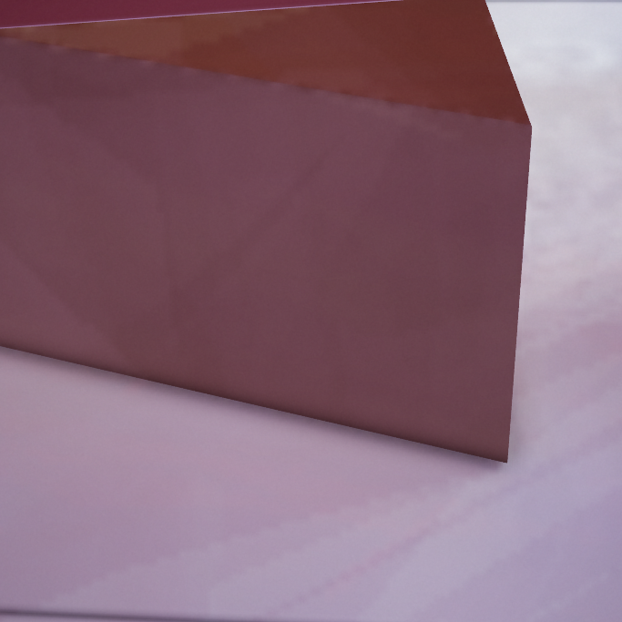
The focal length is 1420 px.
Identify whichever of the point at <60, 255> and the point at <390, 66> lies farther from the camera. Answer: Of the pair the point at <60, 255> and the point at <390, 66>, the one farther out is the point at <60, 255>.
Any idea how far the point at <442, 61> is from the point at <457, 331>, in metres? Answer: A string stretched from the point at <442, 61> to the point at <457, 331> would measure 0.08 metres.
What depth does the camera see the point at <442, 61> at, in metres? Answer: The distance between the lens and the point at <442, 61> is 0.36 metres.
